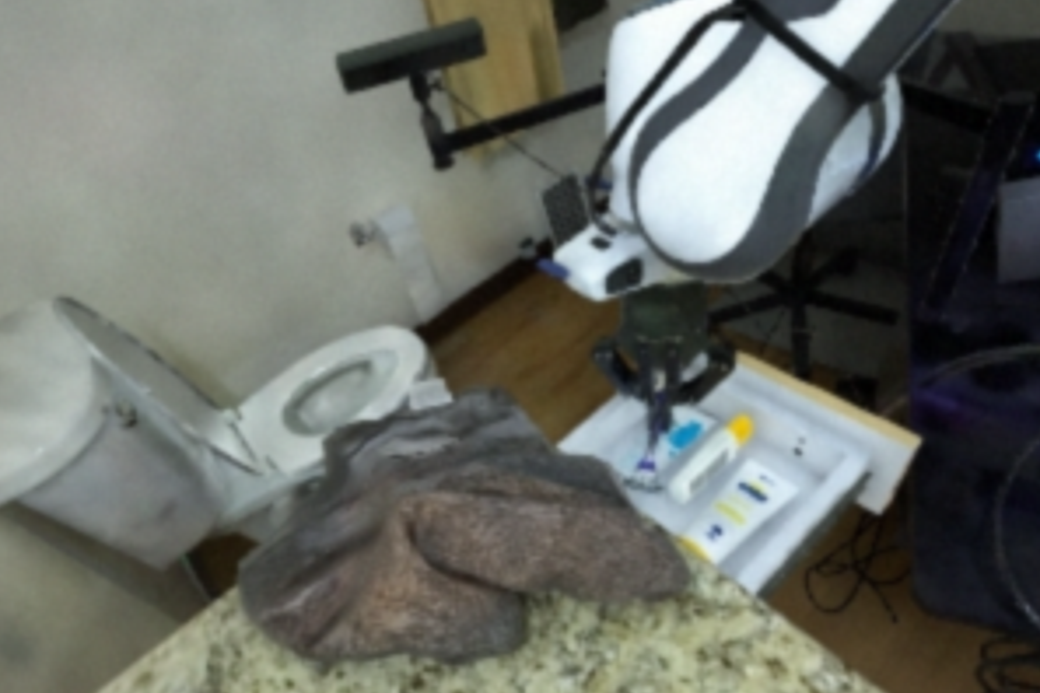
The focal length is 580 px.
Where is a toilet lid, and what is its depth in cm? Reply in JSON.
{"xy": [99, 323], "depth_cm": 106.5}
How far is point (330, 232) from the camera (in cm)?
158.6
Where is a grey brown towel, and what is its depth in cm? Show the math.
Location: (481, 481)
Edge pixels: (242, 595), (612, 466)
Size in the image = √((612 - 242)² + (595 - 466)²) = 392 px
Real size ≈ 31.8 cm
Depth = focal length · real size / size in the image = 580 · 31.8 / 392 = 47.1 cm
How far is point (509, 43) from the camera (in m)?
1.562
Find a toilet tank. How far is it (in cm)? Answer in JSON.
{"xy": [36, 400], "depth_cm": 85.3}
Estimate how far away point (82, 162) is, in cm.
117.8
